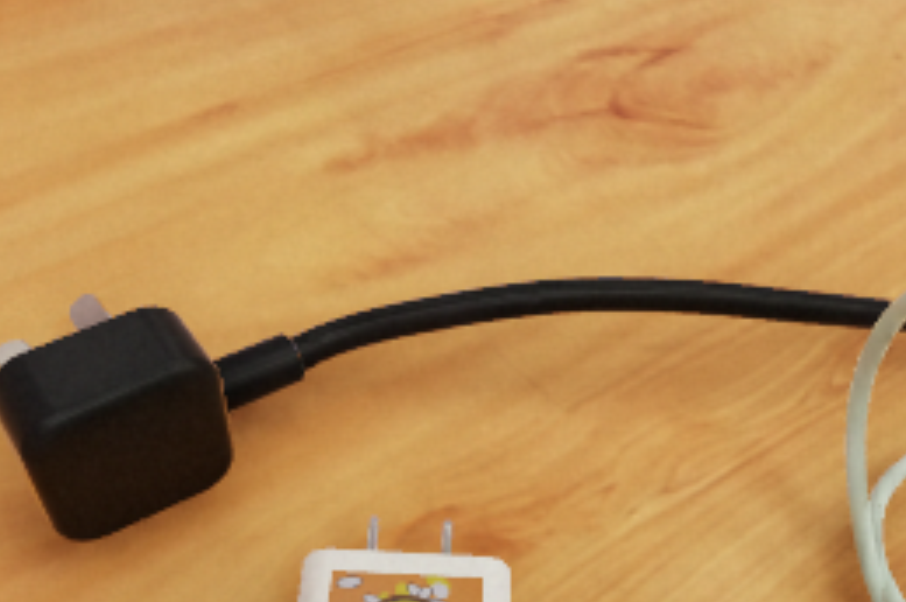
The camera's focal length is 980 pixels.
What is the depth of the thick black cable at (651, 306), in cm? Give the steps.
Actual size ≈ 11.3 cm
Endpoints: (311, 328), (856, 294)
Size in the image = √((856 - 311)² + (328 - 294)²) = 546 px
Distance from the camera = focal length × actual size / size in the image = 980 × 11.3 / 546 = 20.3 cm
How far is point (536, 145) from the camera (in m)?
0.276
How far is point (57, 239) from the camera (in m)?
0.230
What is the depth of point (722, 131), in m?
0.291
